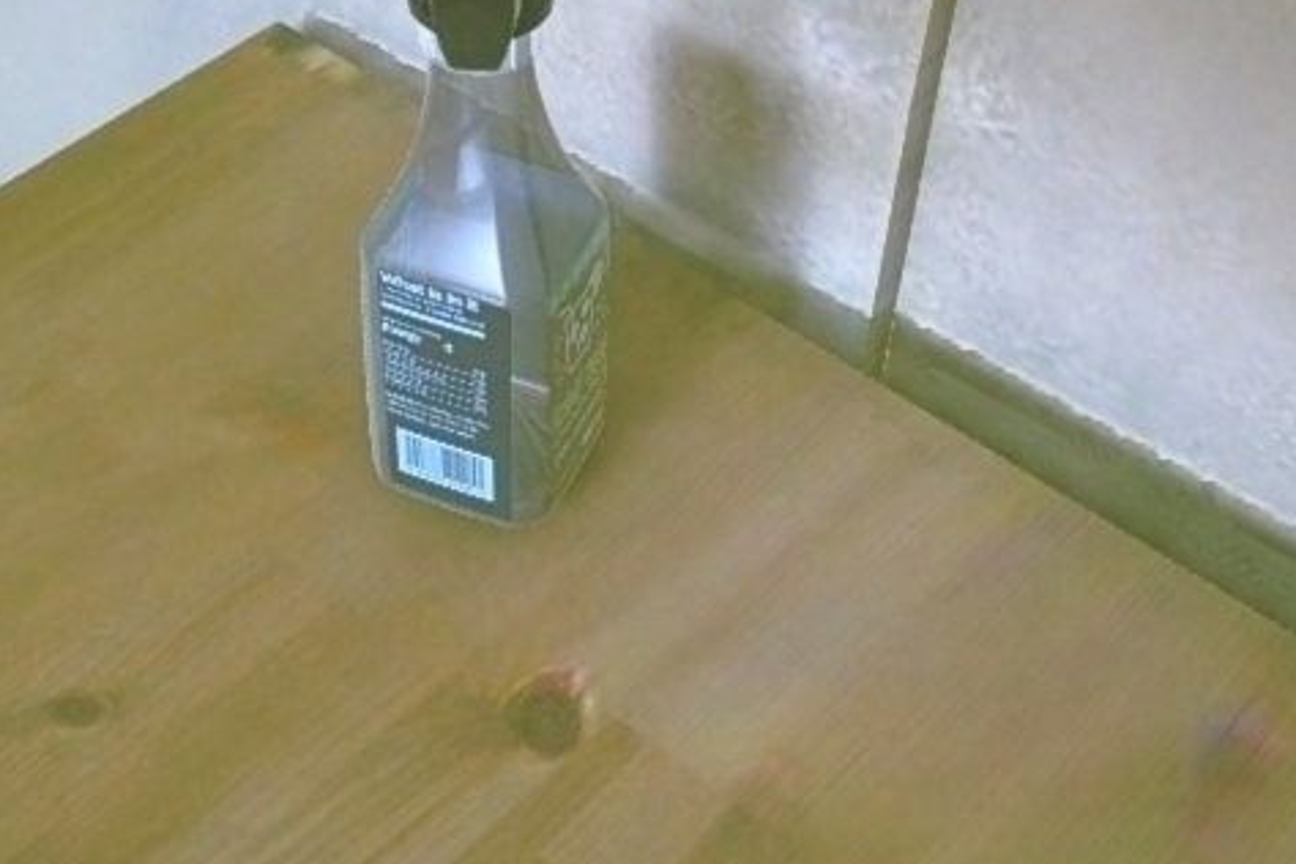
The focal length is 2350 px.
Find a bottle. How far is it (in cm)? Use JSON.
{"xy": [447, 367], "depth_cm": 72.5}
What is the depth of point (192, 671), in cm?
72.9
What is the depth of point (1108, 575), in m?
0.77
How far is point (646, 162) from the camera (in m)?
0.90
